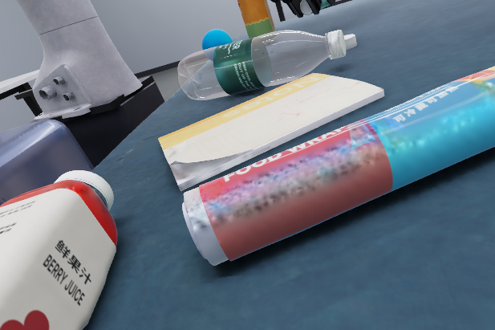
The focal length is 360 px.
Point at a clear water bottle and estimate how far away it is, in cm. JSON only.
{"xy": [290, 55], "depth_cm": 44.8}
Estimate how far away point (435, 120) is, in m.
0.20
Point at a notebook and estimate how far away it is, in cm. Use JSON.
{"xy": [270, 125], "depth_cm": 34.7}
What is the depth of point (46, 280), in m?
0.17
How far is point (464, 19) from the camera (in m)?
0.51
